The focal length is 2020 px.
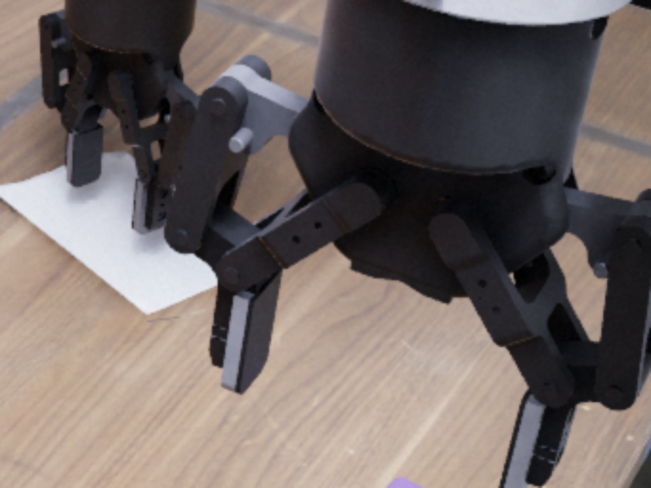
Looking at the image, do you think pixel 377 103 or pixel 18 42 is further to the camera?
pixel 18 42

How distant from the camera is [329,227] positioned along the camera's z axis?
57.4 centimetres

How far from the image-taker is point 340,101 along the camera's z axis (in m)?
0.537

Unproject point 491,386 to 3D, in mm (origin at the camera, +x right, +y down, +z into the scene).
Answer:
(96, 82, 1164)

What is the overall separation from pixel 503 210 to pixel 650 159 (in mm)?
882

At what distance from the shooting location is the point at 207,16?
1.508 metres

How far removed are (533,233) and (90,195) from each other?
746 mm

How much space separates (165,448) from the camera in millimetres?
1073

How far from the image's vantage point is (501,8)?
0.497 meters

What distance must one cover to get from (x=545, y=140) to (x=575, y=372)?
3.09 inches

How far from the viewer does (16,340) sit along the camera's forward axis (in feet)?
3.726

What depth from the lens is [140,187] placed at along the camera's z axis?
1.183 metres

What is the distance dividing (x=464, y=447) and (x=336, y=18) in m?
0.610

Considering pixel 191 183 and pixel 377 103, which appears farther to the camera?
pixel 191 183

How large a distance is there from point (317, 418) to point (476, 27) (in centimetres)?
62.8

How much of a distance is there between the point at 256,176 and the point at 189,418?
0.267 meters

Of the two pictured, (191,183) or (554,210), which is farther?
(191,183)

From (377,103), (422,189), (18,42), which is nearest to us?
(377,103)

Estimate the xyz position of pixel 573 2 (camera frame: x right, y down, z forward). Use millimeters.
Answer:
(61, -60, 501)

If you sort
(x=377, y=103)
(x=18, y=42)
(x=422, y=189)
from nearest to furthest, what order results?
(x=377, y=103) → (x=422, y=189) → (x=18, y=42)

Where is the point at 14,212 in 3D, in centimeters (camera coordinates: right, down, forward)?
(-19.2, -2.0, 124.6)

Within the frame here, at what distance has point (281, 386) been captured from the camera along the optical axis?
1135mm

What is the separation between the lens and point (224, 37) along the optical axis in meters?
1.484
